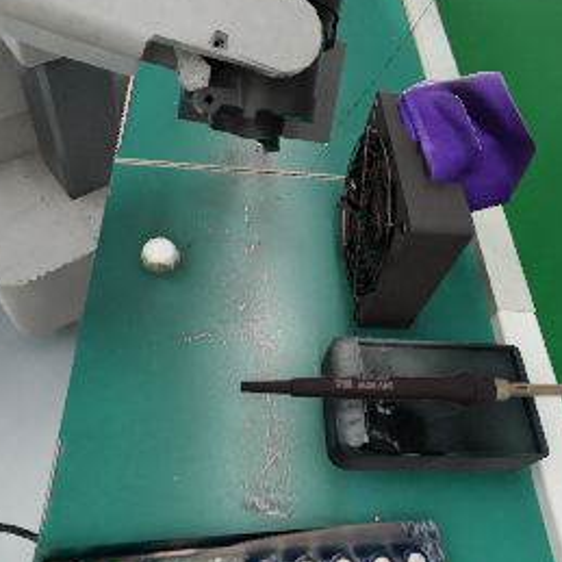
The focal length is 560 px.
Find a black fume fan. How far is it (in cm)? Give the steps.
Position in the image: (393, 200)
Edge pixels: (391, 91), (416, 316)
Size in the image = sqrt((416 - 391)^2 + (316 - 91)^2) = 226 px
True size: about 15.2 cm
Distance from the camera = focal length * true size / size in the image = 560 * 15.2 / 226 = 37.7 cm
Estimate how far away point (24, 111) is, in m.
1.027
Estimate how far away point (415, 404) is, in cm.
34.4
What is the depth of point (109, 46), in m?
0.195
